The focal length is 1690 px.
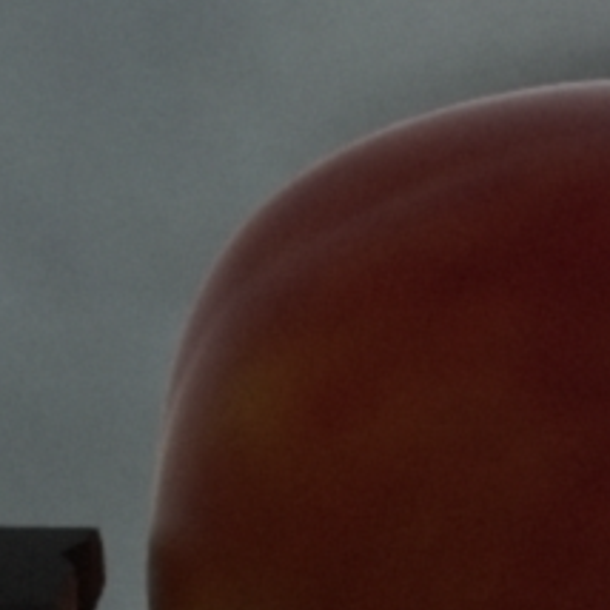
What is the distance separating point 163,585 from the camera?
4.61 inches

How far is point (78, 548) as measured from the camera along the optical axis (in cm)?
12.9

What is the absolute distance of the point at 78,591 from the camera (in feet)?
0.424

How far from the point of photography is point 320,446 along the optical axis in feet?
0.347

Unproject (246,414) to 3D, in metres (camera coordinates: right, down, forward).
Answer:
(-0.004, 0.007, 0.111)

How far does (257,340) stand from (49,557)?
25 mm

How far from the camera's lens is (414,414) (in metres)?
0.104

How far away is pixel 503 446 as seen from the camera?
102 millimetres

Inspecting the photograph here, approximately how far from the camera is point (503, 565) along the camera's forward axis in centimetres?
10.0

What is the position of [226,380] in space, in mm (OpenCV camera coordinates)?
(-5, 5, 115)

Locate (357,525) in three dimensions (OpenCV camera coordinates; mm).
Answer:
(3, 14, 103)

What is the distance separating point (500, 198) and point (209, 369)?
24 millimetres

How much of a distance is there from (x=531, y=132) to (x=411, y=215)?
12 millimetres

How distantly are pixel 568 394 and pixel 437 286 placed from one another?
0.039 feet

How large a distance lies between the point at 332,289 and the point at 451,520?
0.020 metres

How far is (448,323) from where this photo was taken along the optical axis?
0.107 m

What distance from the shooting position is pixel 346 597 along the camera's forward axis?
103 millimetres
